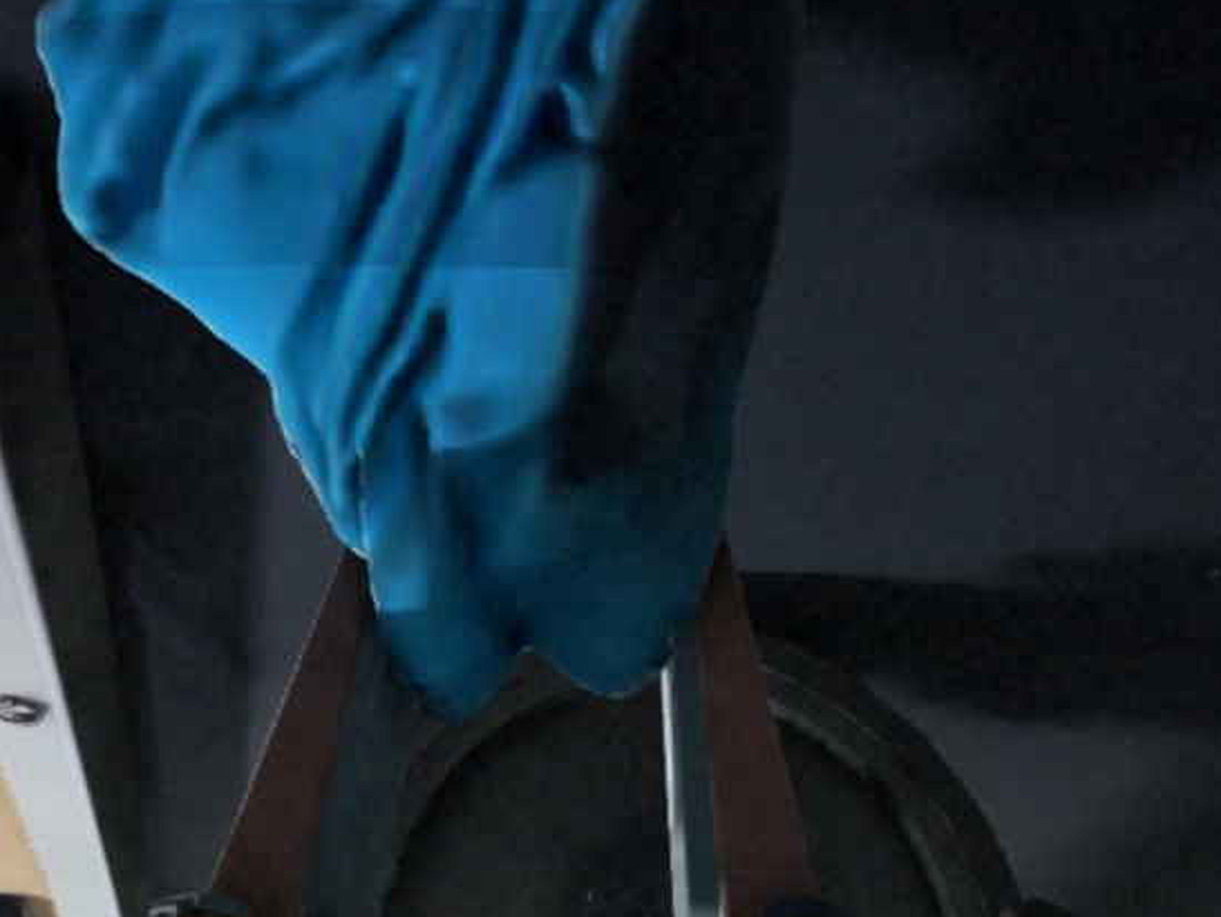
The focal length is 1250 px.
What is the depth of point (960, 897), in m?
0.28
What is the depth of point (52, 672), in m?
0.28
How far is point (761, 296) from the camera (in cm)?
15.0
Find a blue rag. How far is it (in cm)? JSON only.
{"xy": [551, 352], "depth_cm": 14.1}
